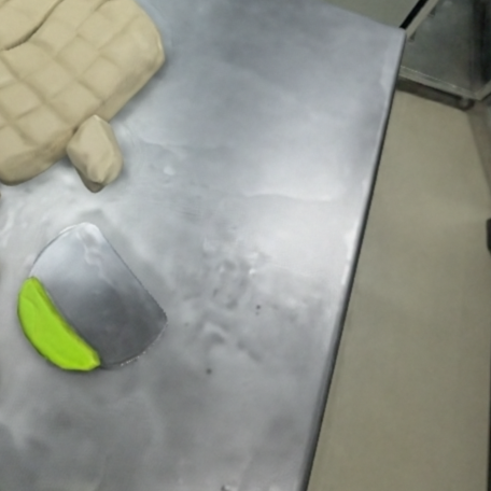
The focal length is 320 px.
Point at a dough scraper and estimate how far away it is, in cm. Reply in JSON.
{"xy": [117, 325], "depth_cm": 33.7}
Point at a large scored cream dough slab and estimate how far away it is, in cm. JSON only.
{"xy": [47, 54], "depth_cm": 41.2}
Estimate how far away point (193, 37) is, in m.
0.494
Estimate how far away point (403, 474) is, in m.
1.028
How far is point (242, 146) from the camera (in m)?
0.432
